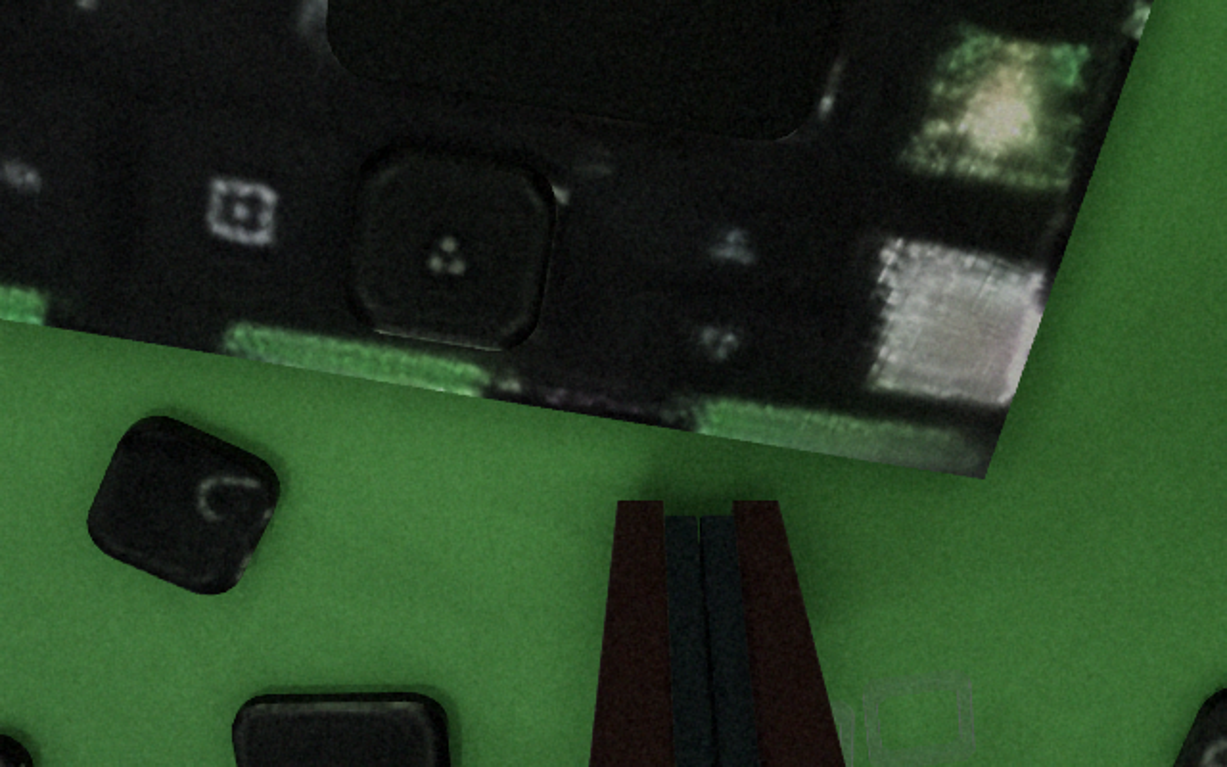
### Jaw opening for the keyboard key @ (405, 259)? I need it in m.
0.017m wide.

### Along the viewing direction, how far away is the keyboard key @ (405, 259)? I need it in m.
It's about 0.115m away.

